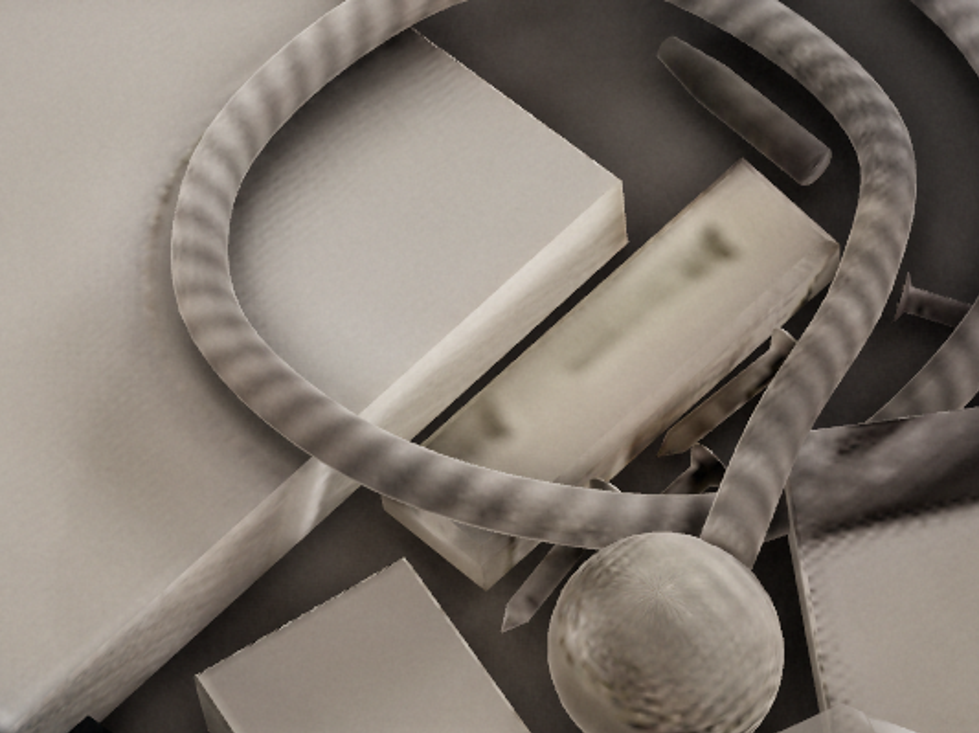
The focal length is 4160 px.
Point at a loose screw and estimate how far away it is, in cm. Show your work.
Pixel: (765, 372)
Edges: (669, 455), (791, 337)
Span in the image = √((791 - 669)² + (455 - 337)²) = 170 px
True span ≈ 2.2 cm
Depth = focal length × true span / span in the image = 4160 × 2.2 / 170 = 53.8 cm
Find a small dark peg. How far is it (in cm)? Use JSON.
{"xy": [794, 158], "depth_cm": 54.2}
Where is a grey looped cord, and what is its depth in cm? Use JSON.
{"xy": [684, 640], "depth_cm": 47.9}
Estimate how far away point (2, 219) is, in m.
0.535
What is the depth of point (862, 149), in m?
0.536
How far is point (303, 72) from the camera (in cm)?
53.6
